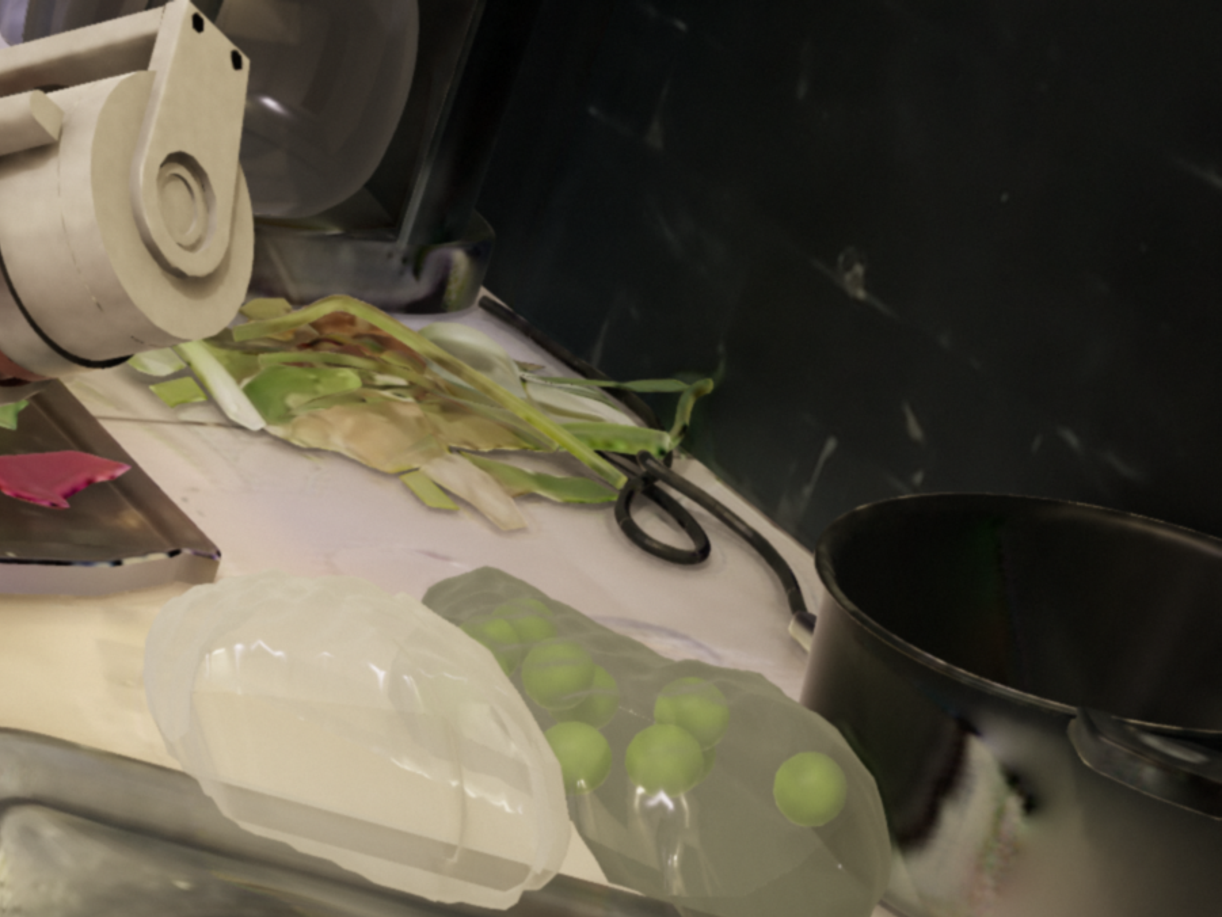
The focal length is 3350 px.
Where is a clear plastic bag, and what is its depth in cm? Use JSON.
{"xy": [431, 749], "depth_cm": 99.1}
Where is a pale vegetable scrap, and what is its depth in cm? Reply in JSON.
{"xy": [469, 480], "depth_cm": 135.9}
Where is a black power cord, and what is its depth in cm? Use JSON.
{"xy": [636, 486], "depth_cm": 139.4}
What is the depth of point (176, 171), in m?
0.796
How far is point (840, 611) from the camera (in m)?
1.131
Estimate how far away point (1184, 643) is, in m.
1.238
